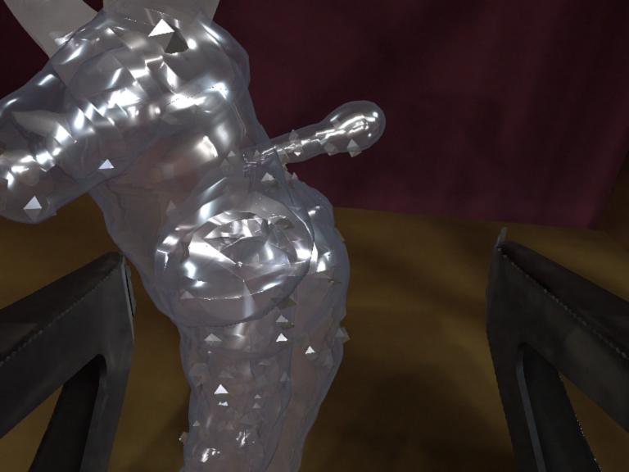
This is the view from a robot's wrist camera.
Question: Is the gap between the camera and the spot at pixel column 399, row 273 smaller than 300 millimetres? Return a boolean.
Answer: true

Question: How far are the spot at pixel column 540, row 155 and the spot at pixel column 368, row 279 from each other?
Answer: 132 millimetres

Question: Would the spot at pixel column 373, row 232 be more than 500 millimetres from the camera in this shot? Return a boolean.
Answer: false

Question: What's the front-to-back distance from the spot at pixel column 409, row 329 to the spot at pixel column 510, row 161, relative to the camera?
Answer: 108 millimetres

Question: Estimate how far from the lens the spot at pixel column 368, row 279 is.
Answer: 232 millimetres

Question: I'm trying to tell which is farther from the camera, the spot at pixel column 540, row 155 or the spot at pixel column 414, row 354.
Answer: the spot at pixel column 540, row 155

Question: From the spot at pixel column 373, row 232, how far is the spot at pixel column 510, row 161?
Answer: 93 millimetres

